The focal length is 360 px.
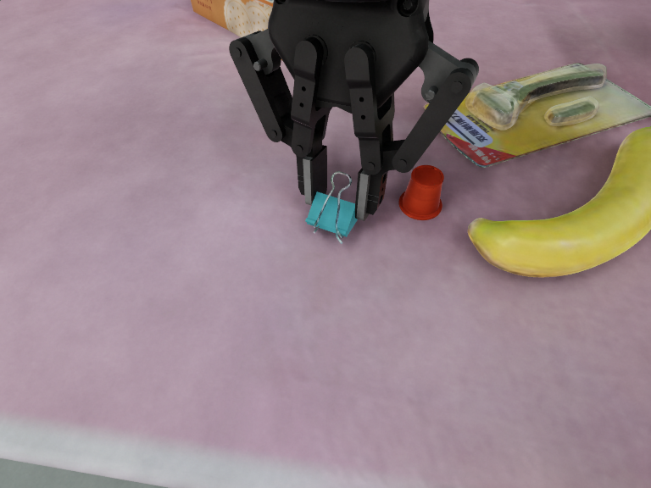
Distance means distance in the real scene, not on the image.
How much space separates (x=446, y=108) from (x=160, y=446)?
0.698 ft

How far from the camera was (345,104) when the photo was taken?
0.633ft

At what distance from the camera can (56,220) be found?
0.27 m

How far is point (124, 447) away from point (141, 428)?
0.40 inches

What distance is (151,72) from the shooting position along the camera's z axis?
39.1 centimetres

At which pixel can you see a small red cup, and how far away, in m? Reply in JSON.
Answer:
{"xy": [428, 196], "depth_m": 0.241}

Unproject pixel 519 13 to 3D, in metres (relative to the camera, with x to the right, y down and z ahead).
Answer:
(0.243, -0.289, 0.452)

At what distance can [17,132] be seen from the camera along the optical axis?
33.2cm

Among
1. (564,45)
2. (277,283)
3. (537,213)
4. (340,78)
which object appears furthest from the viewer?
(564,45)

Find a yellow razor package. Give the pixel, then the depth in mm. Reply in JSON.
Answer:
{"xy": [481, 114], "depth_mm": 317}

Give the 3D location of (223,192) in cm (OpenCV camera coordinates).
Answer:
(-7.9, -3.9, 27.7)

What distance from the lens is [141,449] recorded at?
0.17 meters

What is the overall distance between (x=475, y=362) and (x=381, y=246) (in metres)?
0.09

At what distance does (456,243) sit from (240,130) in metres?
0.21

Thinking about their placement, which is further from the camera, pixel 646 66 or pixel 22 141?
pixel 646 66

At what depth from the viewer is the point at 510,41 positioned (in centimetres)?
40.9

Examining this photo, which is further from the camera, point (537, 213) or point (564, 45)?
point (564, 45)

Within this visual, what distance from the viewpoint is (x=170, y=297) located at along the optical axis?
224 mm

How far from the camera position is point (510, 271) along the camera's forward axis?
21.9 cm

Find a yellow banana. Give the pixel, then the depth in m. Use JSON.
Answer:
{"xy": [579, 238], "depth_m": 0.203}

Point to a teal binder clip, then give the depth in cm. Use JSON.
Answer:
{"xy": [335, 216], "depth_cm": 23.7}
